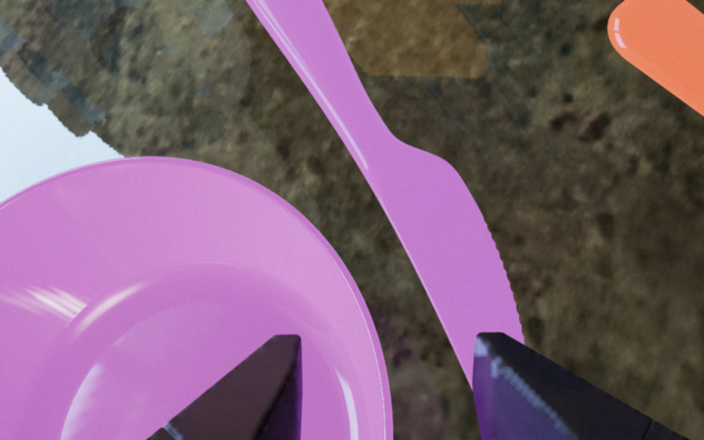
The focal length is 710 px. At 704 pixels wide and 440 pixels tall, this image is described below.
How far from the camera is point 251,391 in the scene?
85 mm

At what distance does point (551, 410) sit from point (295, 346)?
0.124ft

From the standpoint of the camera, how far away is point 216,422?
0.076m

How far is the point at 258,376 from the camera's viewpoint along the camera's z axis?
9.0cm

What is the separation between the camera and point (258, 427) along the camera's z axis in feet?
0.247

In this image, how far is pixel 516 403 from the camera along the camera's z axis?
3.46 inches

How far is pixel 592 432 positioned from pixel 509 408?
18mm

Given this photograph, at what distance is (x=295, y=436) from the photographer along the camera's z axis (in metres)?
0.096

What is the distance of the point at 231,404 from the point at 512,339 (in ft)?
0.144

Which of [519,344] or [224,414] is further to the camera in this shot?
[519,344]

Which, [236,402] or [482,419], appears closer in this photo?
[236,402]

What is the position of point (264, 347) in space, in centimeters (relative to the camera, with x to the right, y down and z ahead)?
(-1.2, 1.8, 10.1)

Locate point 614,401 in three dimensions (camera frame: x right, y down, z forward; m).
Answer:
(0.030, 0.021, 0.081)

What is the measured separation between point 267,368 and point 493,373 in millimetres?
30

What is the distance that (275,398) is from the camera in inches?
3.27

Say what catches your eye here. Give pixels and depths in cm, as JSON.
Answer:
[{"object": "purple knife", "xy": [429, 190], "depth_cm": 18.8}]

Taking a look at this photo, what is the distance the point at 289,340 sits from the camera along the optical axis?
10.4 centimetres
